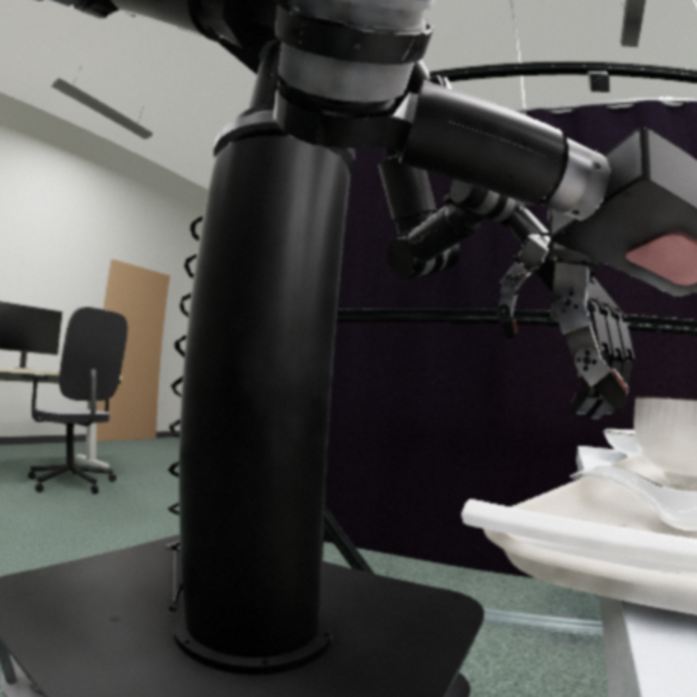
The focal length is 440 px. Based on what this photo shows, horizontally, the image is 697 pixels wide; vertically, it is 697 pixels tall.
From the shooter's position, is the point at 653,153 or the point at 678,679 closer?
the point at 678,679

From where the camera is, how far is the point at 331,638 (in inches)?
17.28

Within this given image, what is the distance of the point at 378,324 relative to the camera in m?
1.926

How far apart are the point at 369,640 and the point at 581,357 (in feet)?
1.338

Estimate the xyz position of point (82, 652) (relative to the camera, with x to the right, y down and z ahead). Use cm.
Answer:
(-29.9, 31.5, 33.2)

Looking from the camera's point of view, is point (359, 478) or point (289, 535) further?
point (359, 478)

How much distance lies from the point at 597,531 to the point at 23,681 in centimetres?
74.2

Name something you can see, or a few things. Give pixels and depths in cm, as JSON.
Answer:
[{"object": "white chopstick", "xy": [608, 534], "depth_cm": 10.1}]

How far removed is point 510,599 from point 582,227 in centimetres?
149.2

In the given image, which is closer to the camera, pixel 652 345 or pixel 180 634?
pixel 180 634

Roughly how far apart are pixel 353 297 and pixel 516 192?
1780 millimetres

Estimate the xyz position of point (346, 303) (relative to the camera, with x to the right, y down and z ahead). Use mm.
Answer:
(-8, -208, 2003)

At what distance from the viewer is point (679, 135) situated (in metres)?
1.336

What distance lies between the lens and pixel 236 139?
0.460 meters

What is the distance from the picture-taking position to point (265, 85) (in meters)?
0.479

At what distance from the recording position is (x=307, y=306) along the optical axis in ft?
1.425

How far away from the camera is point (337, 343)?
2.003 m

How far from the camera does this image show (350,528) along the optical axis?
6.134ft
